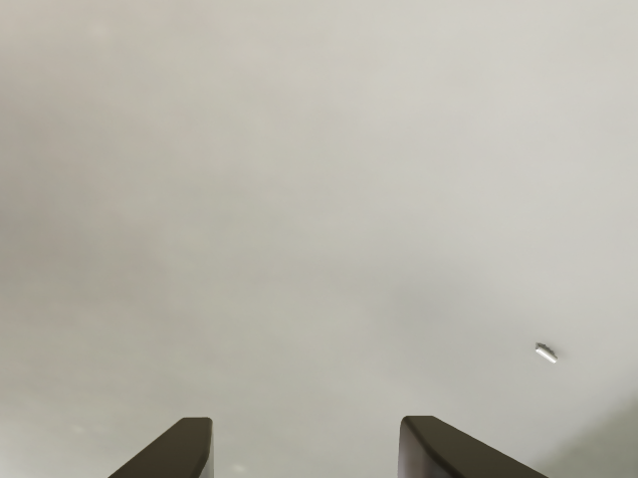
- Would you say the point at 583,234 is less than 13 centimetres from the gripper's fingertips? Write 1 for yes and 0 for no.
- 0
- Which way is the point at 541,397, left or right of the gripper jaws?
- Right
- What is the forward (approach-axis) distance from the jaw tips to the point at 541,397?
- Approx. 19.8 centimetres
